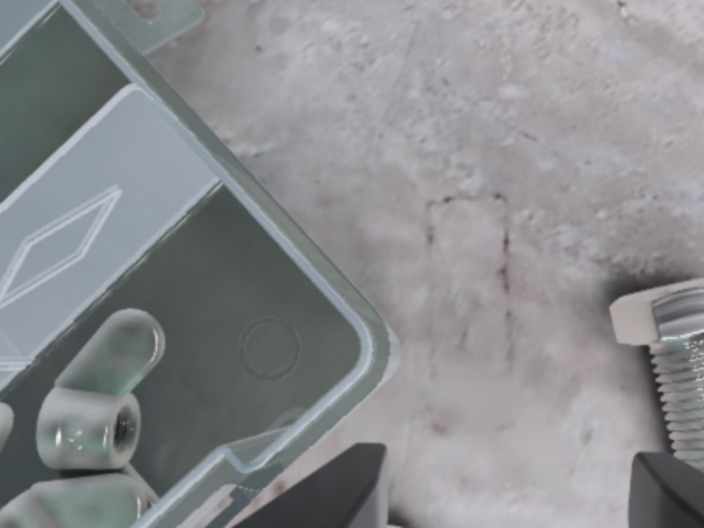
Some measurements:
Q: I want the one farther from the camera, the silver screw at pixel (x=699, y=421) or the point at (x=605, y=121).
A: point at (x=605, y=121)
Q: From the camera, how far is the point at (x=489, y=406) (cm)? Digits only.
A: 18.9
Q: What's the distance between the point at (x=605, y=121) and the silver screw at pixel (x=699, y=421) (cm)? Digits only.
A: 7.1
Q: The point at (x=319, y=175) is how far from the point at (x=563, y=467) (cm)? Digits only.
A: 8.9
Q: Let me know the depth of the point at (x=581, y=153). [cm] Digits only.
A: 19.1
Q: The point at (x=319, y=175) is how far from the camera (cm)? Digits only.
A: 20.4
